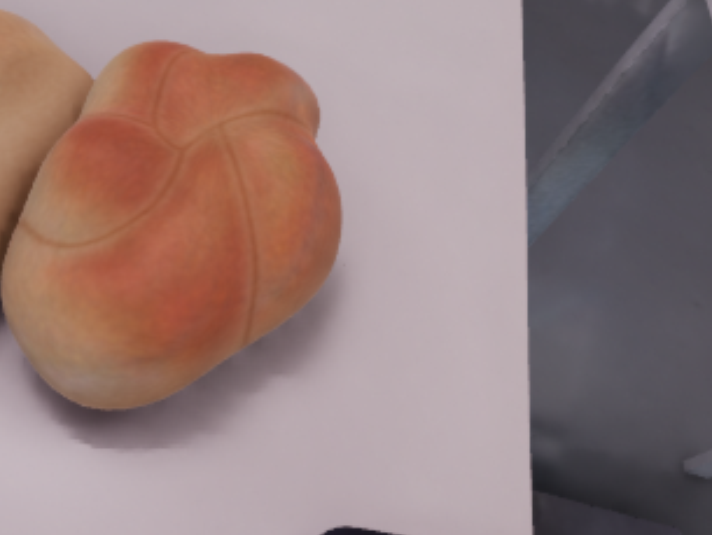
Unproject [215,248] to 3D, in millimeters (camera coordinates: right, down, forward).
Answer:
(-30, -4, 138)

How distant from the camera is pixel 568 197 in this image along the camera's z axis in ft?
2.057

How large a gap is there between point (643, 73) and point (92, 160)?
1.581 ft

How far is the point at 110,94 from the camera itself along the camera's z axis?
0.155m

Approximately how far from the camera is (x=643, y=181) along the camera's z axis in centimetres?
149.8

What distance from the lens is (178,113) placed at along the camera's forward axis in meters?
0.151

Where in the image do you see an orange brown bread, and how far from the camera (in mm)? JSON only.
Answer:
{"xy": [227, 225], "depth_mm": 140}

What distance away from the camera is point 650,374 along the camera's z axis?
47.52 inches

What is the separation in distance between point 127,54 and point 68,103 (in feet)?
0.065

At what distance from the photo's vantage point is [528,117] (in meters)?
1.493

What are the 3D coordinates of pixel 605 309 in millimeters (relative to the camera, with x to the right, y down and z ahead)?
(462, 78, 1258)

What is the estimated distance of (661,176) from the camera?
1.528 meters

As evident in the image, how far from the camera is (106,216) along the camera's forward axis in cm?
13.4
